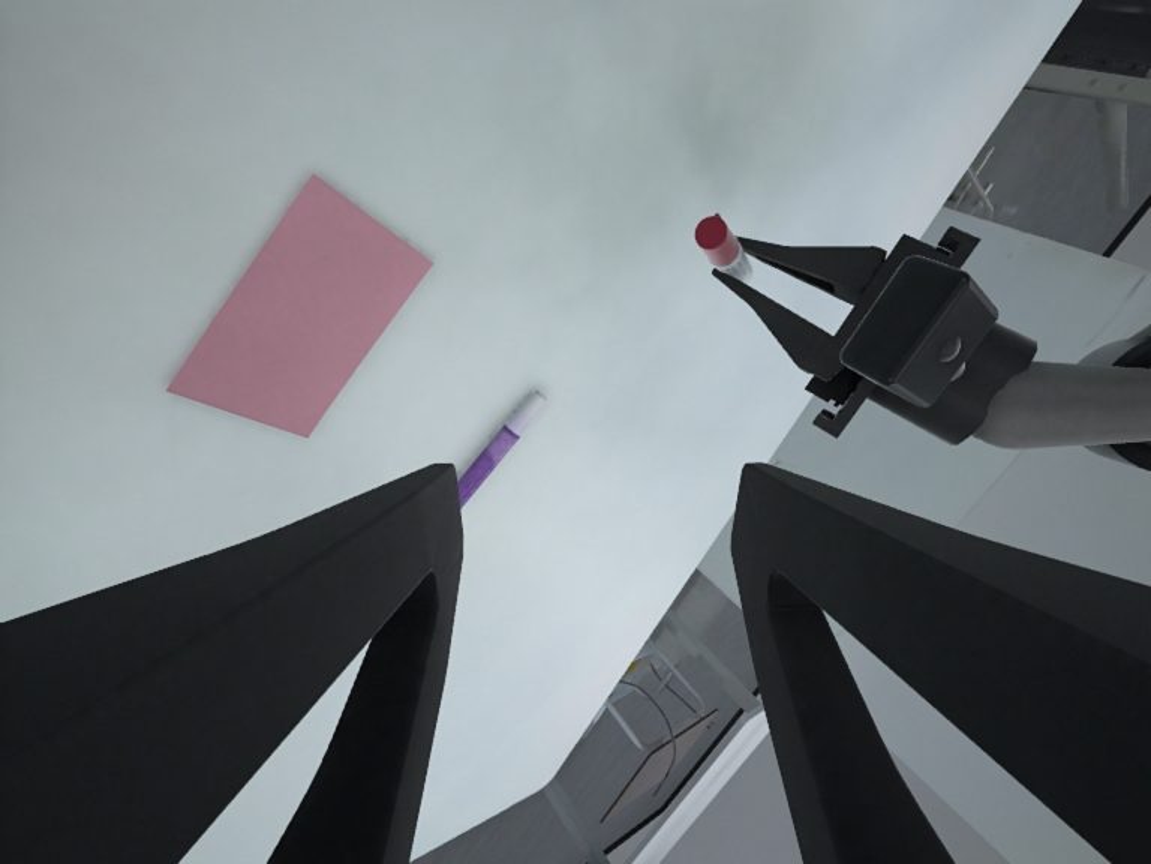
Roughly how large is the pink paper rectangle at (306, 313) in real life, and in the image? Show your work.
Actual size ≈ 12.3 cm
Endpoints: (236, 415), (372, 218)
Size in the image = √((372 - 236)² + (415 - 218)²) = 239 px
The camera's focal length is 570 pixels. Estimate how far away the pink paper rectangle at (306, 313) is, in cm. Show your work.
Depth = focal length × actual size / size in the image = 570 × 12.3 / 239 = 29.3 cm
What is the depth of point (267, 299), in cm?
27.2
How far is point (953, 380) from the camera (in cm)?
24.8
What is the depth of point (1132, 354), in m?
0.225
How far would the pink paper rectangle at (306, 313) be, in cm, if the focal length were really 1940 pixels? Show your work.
Depth = focal length × actual size / size in the image = 1940 × 12.3 / 239 = 99.8 cm
